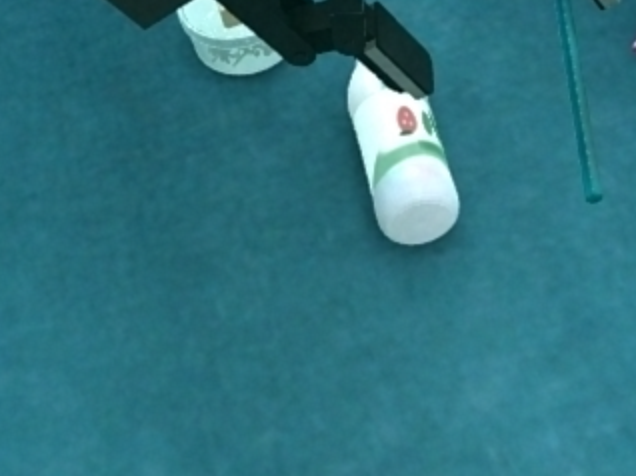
1. In this picture, how far from the camera is the pencil at pixel <567, 15>?
around 508 mm
2. In this picture, how far from the camera is the spot at pixel <261, 455>?
around 510 mm
3. In this picture, how far from the camera is the spot at pixel <443, 471>?
around 494 mm
4. In this picture, how far from the camera is the spot at pixel <73, 195>?
around 612 mm
5. In this picture, how far from the camera is the spot at pixel <327, 99>?
around 625 mm
6. In this picture, how far from the camera is the spot at pixel <209, 411>?
around 527 mm
7. How far from the camera would you say the spot at pixel <317, 415> is?
around 518 mm
8. Report the point-to-point distance between the pencil at pixel <567, 15> and the spot at pixel <317, 415>.
around 205 mm
